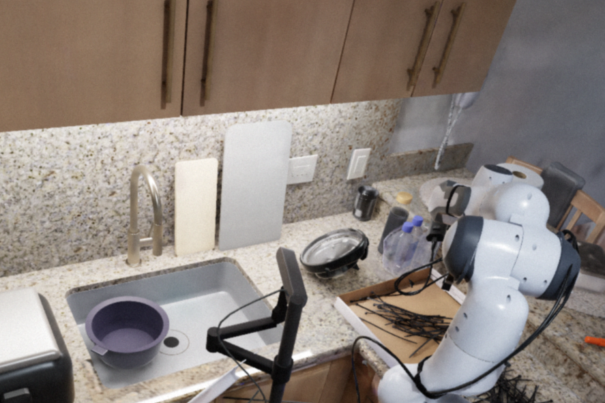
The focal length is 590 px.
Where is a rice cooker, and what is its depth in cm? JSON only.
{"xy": [0, 382], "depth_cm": 118.6}
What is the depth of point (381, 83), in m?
1.535
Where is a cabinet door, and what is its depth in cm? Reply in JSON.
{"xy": [392, 45], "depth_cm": 147.5}
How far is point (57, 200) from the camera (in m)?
1.634
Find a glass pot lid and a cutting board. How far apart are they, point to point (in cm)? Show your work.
Glass pot lid: pixel (348, 244), depth ≈ 191.8 cm
Cutting board: pixel (248, 150), depth ≈ 181.4 cm
Gap in the image plane ≈ 42.9 cm
Depth gap = 191.8 - 181.4 = 10.4 cm
Straight-line distance = √(gap in the image plane² + depth gap²) = √(42.9² + 10.4²) = 44.1 cm
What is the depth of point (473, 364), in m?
0.967
